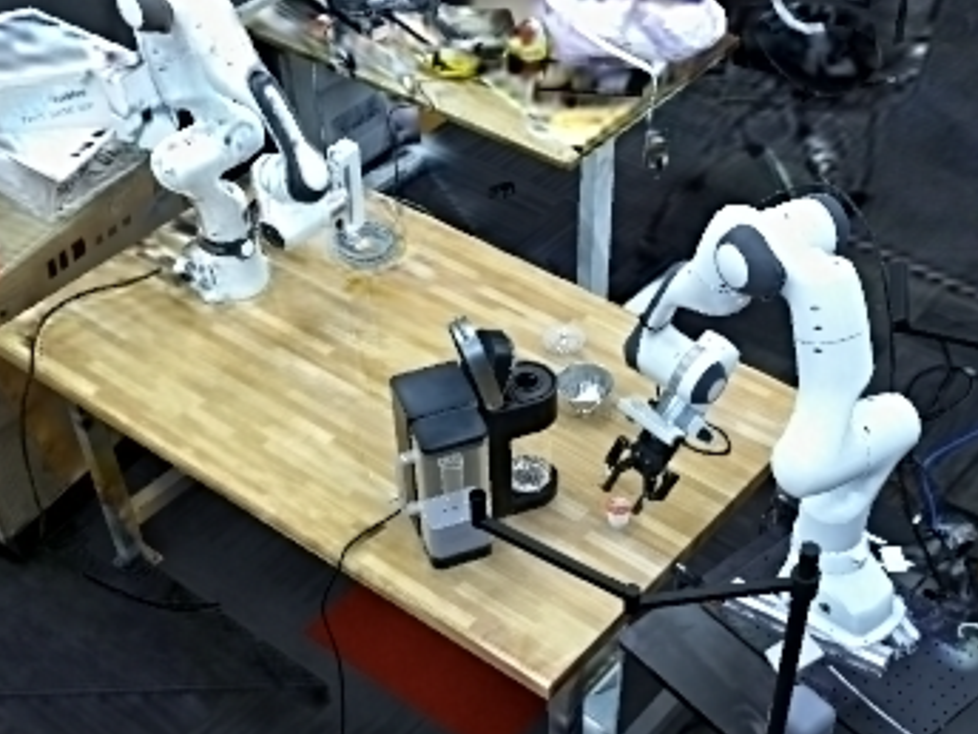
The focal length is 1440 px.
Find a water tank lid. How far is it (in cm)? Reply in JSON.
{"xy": [459, 419], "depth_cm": 244.6}
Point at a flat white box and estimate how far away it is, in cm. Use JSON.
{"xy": [18, 163], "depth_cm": 325.5}
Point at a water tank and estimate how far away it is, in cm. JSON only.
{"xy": [453, 473], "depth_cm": 246.1}
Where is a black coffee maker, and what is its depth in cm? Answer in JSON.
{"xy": [521, 394], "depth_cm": 254.8}
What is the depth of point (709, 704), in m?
2.414
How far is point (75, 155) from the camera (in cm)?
325.6
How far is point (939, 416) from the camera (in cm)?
396.2
